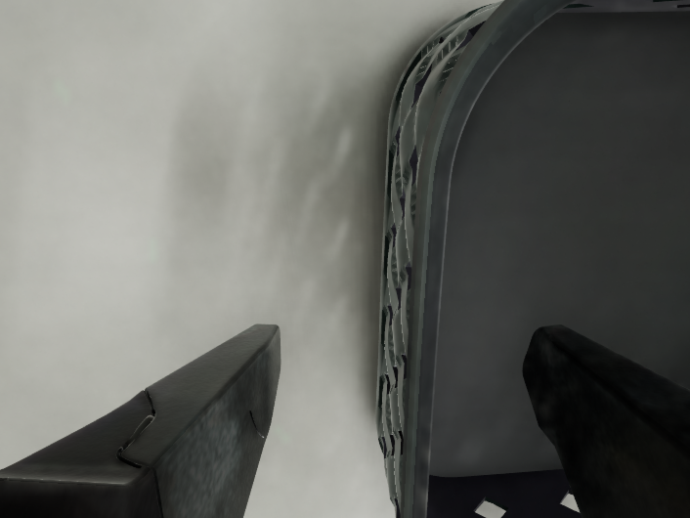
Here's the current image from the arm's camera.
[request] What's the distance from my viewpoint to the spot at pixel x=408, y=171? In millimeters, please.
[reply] Its depth is about 98 mm.
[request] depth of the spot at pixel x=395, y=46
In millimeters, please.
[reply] Close to 118 mm.
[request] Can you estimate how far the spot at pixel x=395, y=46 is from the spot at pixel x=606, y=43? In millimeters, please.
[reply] Straight line: 45 mm.
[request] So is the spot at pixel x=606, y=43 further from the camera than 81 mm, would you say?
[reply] Yes.
